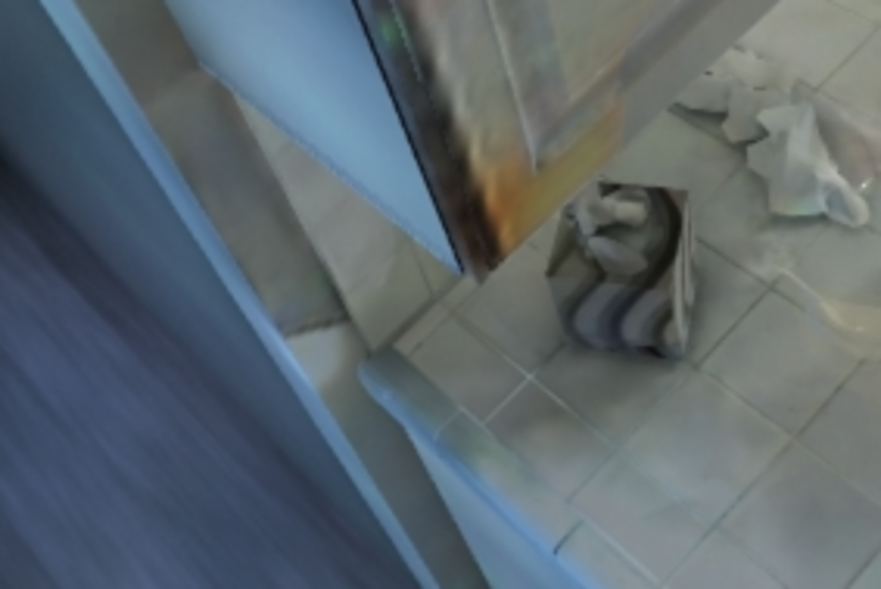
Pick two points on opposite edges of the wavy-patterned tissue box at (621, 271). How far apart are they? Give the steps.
True size ≈ 16.8 cm
Edges: (610, 352), (634, 183)
Apparent size = √((634 - 610)² + (352 - 183)²) = 171 px
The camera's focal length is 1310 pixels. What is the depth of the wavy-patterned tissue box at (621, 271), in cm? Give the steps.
Depth = focal length · true size / apparent size = 1310 · 16.8 / 171 = 128.7 cm
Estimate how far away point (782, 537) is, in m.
1.125
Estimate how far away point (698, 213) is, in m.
1.348
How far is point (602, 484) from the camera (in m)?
1.195
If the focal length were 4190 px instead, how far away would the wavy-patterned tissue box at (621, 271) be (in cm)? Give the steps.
Depth = focal length · true size / apparent size = 4190 · 16.8 / 171 = 411.6 cm
